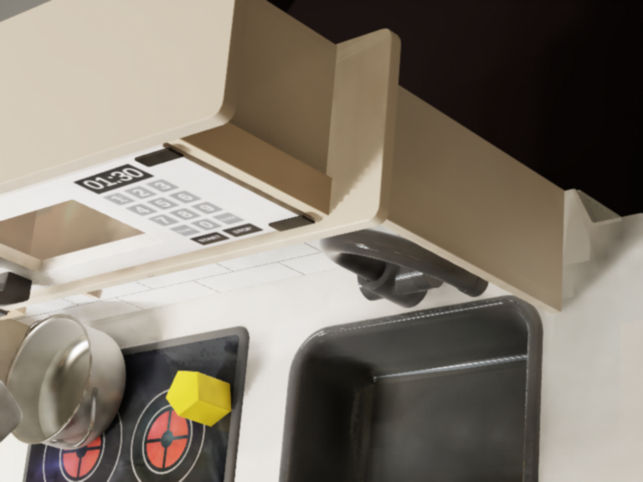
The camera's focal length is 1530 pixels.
- how far away is the yellow block near (x=214, y=394) from the camera in this shot
- Close to 4.2 ft.
- Find the distance between the silver pot near (x=84, y=383) and the camera.
- Around 4.7 ft.
- Depth estimate for the spot at pixel (x=325, y=24), please.
- Somewhere near 7.3 ft.
- Between the spot at pixel (x=508, y=359) and the spot at pixel (x=244, y=171), which is nearer the lens?
- Should be the spot at pixel (x=244, y=171).
